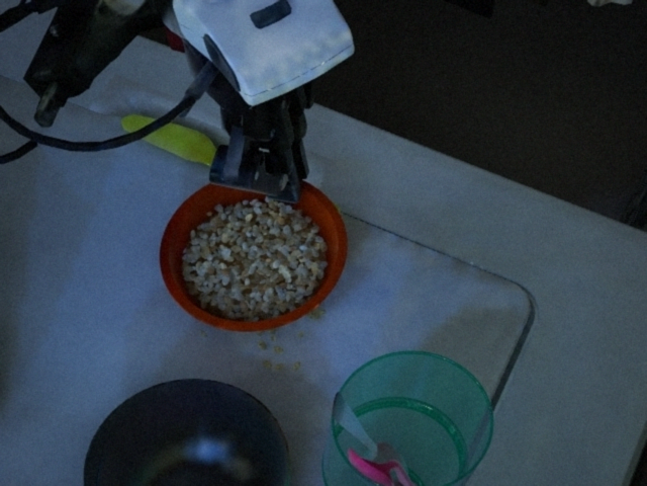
please estimate depth for the translucent spoon near column 372, row 455
(Unit: centimeters) Reply in plain English.
83.2 centimetres from the camera.
the spot at pixel column 107, row 461 further than 100 centimetres from cam
(Y/N)
N
I'd like to know the distance between the spot at pixel column 59, row 192 and the translucent spoon near column 372, row 455. (Unit: centimeters) Reply in plain English.
Straight line: 30.9 centimetres.
Along the viewing direction, how far away is the spot at pixel column 148, row 216? (Unit: centimeters) Reply in plain English.
Depth: 99.2 centimetres.
Depth estimate for the spot at pixel column 325, row 252, please. (Unit: centimeters) Reply in plain English.
Looks like 94.0 centimetres.
How far into the scene is the spot at pixel column 59, row 192, counting from the camera? (Unit: centimeters) Reply in plain English.
100.0 centimetres, roughly.
I'd like to know how much farther the spot at pixel column 117, row 159 is than the spot at pixel column 294, row 98 from where the camera is. (Unit: centimeters) Reply in plain English.
Around 14.5 centimetres, I think.
What's the camera's distance to the spot at pixel column 62, row 251? (Unit: centimeters) Reply in plain English.
The spot at pixel column 62, row 251 sits about 97.1 centimetres away.
